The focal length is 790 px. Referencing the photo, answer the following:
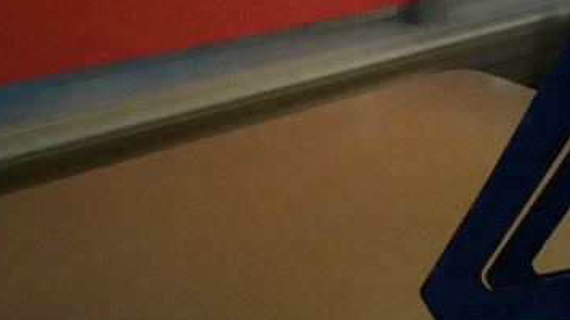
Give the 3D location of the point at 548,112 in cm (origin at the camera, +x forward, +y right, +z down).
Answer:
(17.0, 5.8, -1.0)

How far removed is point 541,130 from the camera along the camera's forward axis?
0.172 m

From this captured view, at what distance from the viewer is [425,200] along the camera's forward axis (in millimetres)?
640

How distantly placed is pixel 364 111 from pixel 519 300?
661 millimetres

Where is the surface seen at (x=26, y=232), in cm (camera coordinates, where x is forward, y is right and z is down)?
(62.5, -19.3, 5.4)

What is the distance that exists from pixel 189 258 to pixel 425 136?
0.952 feet

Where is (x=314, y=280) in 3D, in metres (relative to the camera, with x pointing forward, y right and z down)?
(0.542, 0.021, 0.081)

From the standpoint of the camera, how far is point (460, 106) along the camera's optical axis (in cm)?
83.6

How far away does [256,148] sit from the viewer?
755mm

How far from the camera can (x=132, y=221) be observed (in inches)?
24.91

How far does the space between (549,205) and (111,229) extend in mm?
426

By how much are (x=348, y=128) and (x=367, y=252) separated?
9.41 inches

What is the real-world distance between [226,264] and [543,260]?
0.732 ft

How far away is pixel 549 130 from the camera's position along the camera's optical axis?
6.72 inches

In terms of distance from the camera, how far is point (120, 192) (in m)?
0.680

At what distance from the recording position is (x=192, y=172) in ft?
2.336

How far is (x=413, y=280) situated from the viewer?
0.534 meters

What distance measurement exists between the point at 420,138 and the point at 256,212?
20.6 cm
